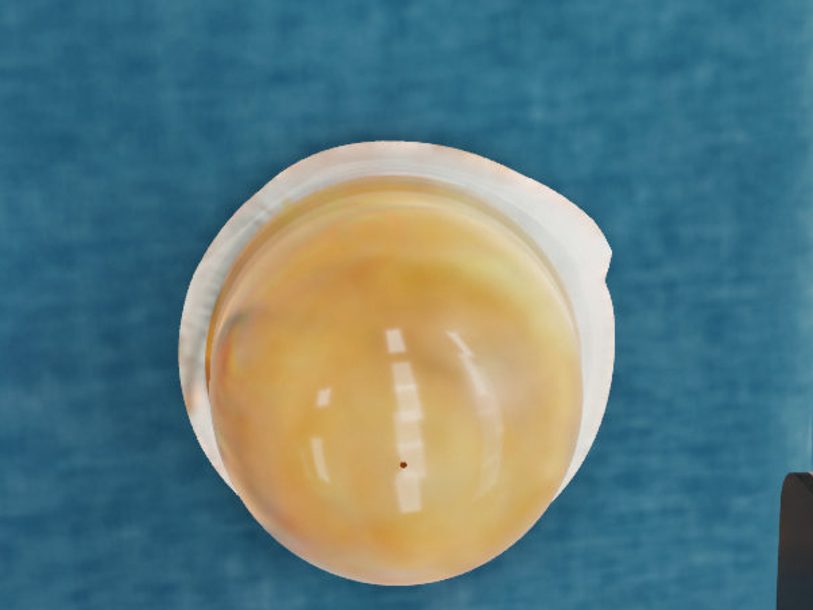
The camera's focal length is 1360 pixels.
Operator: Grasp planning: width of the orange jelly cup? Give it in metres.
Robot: roughly 0.086 m
